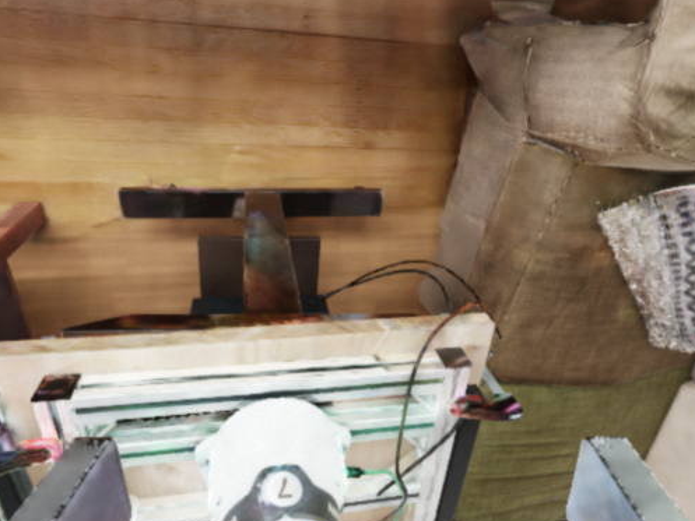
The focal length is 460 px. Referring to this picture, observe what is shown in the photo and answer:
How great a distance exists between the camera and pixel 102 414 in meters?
0.52

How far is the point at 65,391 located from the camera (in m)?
0.51

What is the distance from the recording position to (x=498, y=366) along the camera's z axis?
1.03 metres

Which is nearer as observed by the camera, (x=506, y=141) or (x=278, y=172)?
(x=506, y=141)

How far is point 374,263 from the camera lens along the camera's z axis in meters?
1.38

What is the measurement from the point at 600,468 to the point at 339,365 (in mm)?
517

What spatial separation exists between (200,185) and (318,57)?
16.93 inches

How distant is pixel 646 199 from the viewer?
32.22 inches

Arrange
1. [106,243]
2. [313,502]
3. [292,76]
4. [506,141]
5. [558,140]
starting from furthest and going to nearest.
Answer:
[106,243]
[292,76]
[506,141]
[558,140]
[313,502]

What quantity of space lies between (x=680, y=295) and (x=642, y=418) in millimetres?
484

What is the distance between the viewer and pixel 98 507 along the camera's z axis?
81mm

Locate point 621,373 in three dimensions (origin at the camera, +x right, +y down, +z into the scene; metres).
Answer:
(0.657, 0.270, 1.101)

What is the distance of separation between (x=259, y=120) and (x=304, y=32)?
230mm

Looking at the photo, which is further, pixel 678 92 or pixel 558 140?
pixel 558 140

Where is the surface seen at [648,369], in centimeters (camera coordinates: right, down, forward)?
(73.5, 26.5, 112.2)

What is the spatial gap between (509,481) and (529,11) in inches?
45.88

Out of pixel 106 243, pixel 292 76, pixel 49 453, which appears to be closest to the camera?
pixel 49 453

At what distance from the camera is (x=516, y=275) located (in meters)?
0.92

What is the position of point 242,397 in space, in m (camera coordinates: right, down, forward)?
(-0.124, 0.160, 0.548)

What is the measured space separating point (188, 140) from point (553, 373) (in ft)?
3.36

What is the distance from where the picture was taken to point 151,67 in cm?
103.4

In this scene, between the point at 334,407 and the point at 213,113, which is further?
the point at 213,113

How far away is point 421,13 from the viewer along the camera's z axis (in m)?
1.09
